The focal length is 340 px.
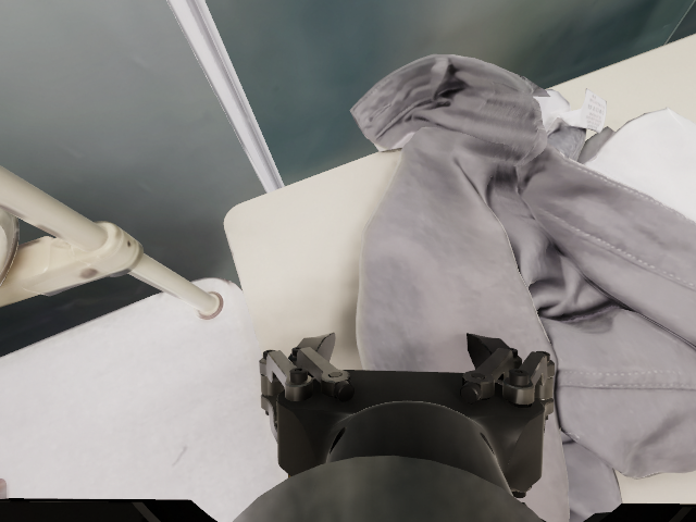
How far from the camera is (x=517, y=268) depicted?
23.9cm

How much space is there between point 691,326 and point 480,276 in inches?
5.33

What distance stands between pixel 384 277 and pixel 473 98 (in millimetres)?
221

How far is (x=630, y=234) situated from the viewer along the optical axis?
0.738 ft

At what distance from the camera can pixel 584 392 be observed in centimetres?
20.5

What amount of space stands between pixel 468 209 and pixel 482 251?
49 millimetres

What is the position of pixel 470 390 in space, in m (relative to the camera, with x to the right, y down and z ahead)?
(0.042, 0.044, 0.112)

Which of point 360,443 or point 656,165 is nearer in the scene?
point 360,443

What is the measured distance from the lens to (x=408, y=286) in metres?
0.24

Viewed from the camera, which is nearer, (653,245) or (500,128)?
(653,245)

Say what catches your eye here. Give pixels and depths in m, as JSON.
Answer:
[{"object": "beige thread stand", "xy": [19, 272], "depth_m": 0.218}]

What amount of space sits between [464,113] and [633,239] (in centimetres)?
19.6

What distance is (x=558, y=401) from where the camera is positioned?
20.5cm

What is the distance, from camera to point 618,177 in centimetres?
28.8

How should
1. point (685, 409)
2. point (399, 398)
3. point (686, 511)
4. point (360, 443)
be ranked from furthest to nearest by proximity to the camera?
point (685, 409) → point (399, 398) → point (360, 443) → point (686, 511)

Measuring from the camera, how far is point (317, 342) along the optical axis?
19.2 centimetres

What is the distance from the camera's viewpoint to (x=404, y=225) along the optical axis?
0.26 metres

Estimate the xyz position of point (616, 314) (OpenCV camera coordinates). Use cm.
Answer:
(19.3, 3.9, 23.2)
